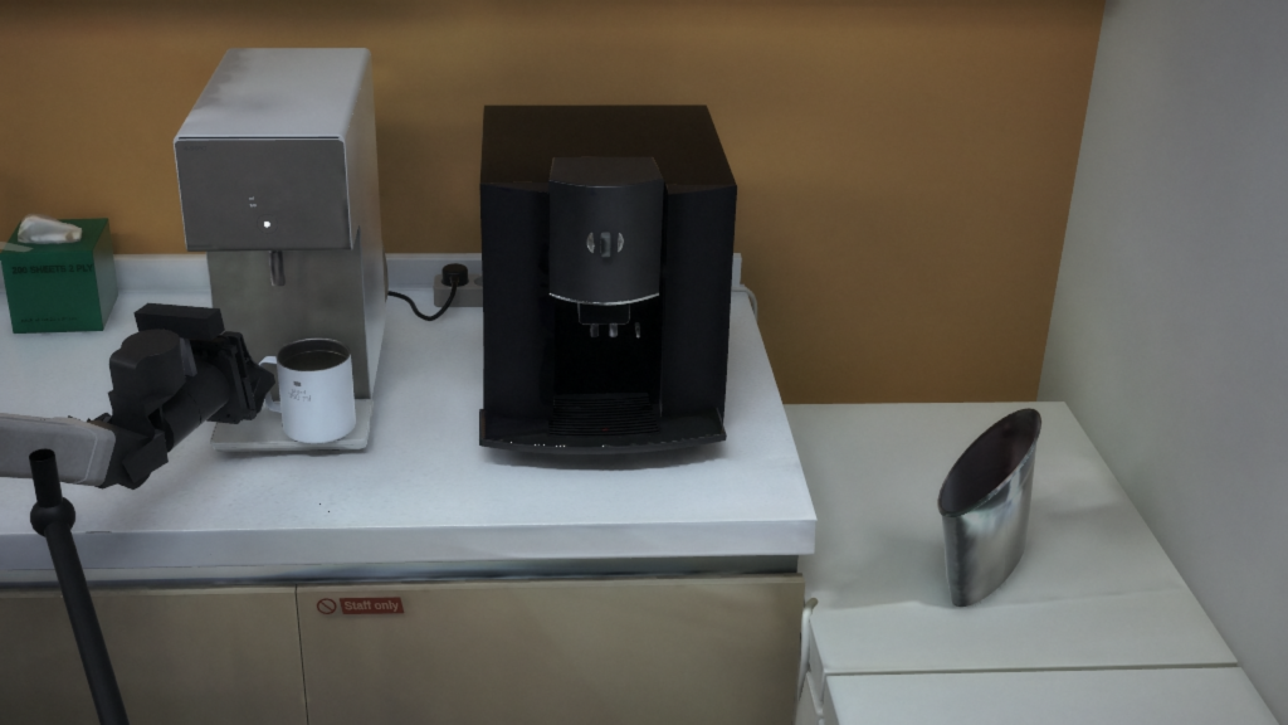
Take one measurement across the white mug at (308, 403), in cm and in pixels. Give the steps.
Physical size ≈ 12.3 cm
Edge pixels: (303, 339), (312, 444)
Size in the image = sqrt((312 - 303)^2 + (444 - 339)^2) = 105 px
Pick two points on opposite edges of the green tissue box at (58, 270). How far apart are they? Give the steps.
Physical size ≈ 15.0 cm
Edge pixels: (57, 219), (60, 332)
Size in the image = sqrt((60 - 57)^2 + (332 - 219)^2) = 113 px
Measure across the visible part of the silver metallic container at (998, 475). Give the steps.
Physical size ≈ 22.1 cm
Edge pixels: (971, 605), (994, 424)
Size in the image = sqrt((994 - 971)^2 + (605 - 424)^2) = 182 px
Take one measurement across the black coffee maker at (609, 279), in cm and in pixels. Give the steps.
Physical size ≈ 28.1 cm
Edge pixels: (483, 279), (731, 279)
Size in the image = 731 - 483 = 248 px
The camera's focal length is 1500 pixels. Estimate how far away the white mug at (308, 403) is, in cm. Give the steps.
Depth = focal length * physical size / size in the image = 1500 * 12.3 / 105 = 175.7 cm
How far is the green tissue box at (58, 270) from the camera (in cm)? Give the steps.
Depth = focal length * physical size / size in the image = 1500 * 15.0 / 113 = 199.1 cm
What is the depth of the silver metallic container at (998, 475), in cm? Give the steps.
Depth = focal length * physical size / size in the image = 1500 * 22.1 / 182 = 182.1 cm
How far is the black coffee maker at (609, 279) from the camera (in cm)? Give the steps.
Depth = focal length * physical size / size in the image = 1500 * 28.1 / 248 = 170.0 cm
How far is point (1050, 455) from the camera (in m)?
2.046
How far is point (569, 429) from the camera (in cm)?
173.9
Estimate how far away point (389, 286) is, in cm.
214.1
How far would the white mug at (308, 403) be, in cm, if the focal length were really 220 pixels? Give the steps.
Depth = focal length * physical size / size in the image = 220 * 12.3 / 105 = 25.8 cm
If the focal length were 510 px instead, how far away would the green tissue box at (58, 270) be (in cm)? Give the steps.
Depth = focal length * physical size / size in the image = 510 * 15.0 / 113 = 67.7 cm
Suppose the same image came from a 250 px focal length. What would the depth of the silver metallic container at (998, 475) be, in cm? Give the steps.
Depth = focal length * physical size / size in the image = 250 * 22.1 / 182 = 30.4 cm
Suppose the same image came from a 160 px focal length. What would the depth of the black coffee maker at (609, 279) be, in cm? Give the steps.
Depth = focal length * physical size / size in the image = 160 * 28.1 / 248 = 18.1 cm
